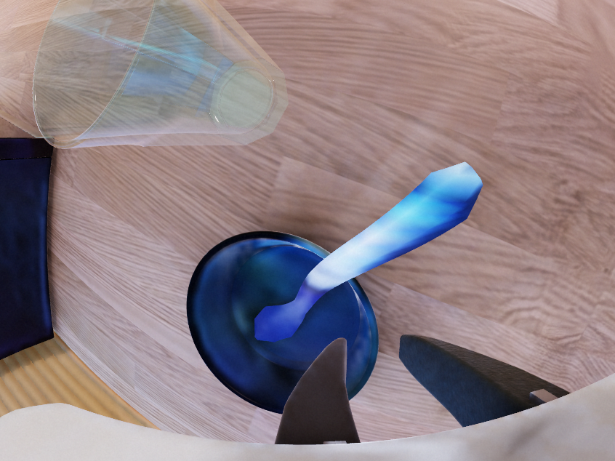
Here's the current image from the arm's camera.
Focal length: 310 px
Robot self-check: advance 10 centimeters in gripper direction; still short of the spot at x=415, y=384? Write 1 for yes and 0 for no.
0
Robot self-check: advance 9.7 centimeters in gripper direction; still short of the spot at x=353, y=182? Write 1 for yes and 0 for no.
0
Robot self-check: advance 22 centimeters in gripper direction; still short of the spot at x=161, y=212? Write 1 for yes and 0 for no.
0
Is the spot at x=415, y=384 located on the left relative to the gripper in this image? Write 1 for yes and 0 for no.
0
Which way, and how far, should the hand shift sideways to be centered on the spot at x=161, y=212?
15.4 centimeters left
